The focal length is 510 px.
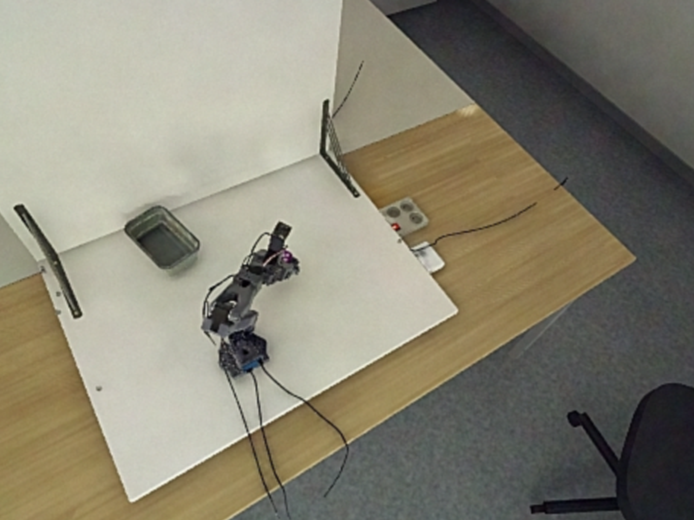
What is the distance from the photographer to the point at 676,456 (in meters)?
1.376

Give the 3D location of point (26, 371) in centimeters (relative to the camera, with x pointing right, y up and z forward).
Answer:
(-67.0, -23.4, 108.2)

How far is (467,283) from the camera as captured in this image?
1304 mm

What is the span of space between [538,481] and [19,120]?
1823 millimetres

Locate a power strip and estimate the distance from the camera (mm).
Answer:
(397, 212), 1402 mm

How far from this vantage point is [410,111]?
64.49 inches

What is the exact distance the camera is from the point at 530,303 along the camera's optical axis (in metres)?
1.290

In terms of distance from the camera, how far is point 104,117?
1.013 metres

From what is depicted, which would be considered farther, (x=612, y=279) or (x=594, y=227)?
(x=612, y=279)

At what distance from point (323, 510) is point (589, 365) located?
117.4 centimetres

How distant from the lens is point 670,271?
232.6 centimetres

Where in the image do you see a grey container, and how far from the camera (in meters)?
[162, 230], 1.280 meters

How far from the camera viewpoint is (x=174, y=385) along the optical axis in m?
1.077

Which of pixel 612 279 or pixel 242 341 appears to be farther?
pixel 612 279

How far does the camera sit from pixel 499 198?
147.3 cm

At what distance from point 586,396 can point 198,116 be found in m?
1.717

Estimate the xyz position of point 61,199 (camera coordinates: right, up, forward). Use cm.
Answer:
(-61.3, 13.0, 110.8)

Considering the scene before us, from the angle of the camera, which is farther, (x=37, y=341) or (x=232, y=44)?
(x=37, y=341)

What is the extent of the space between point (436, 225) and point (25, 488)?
42.60 inches
